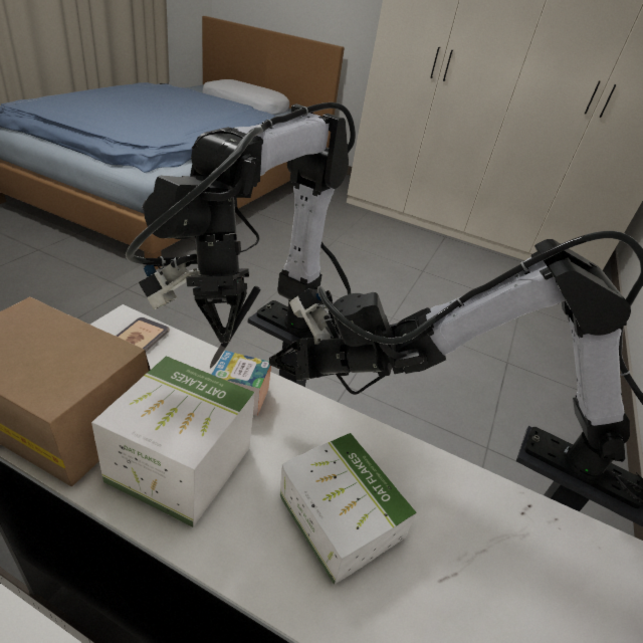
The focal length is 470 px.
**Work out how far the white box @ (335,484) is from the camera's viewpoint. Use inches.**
27.3 in

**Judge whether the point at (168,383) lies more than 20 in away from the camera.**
Yes

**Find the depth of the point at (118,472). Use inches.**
27.1 in

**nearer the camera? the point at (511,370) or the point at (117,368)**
The point at (117,368)

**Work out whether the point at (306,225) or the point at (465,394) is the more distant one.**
The point at (465,394)

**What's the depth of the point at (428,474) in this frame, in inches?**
32.3 in

